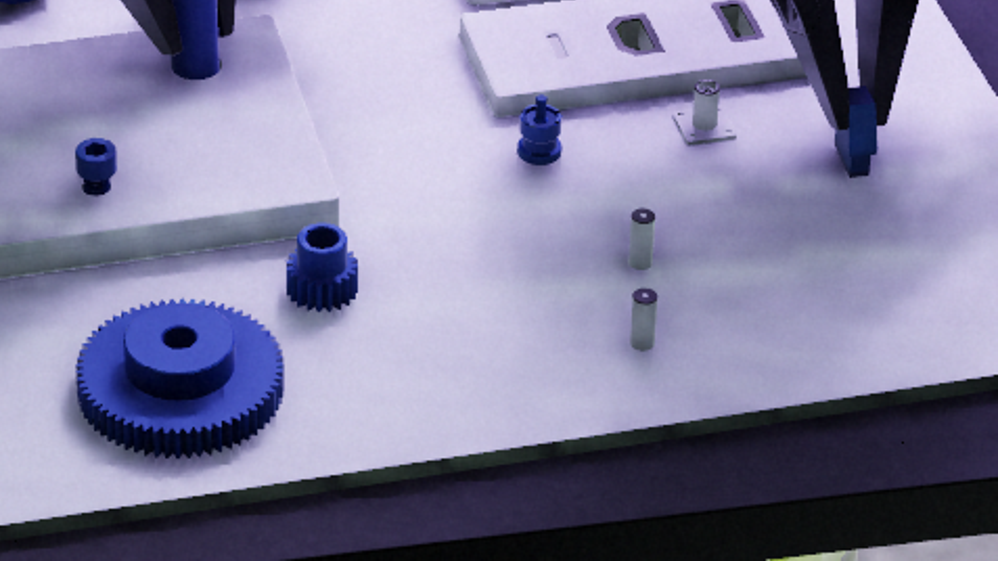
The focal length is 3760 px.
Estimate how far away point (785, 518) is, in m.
1.111
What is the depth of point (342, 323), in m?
1.162
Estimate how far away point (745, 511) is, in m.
1.107
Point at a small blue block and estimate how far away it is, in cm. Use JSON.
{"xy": [865, 109], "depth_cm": 121.5}
